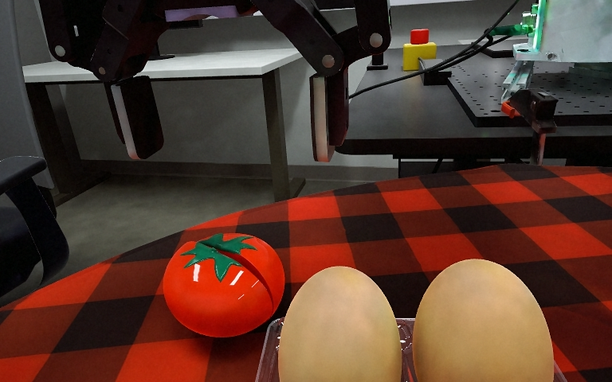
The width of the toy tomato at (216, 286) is 5.7 cm.
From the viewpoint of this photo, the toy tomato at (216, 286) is 18.4 cm away.
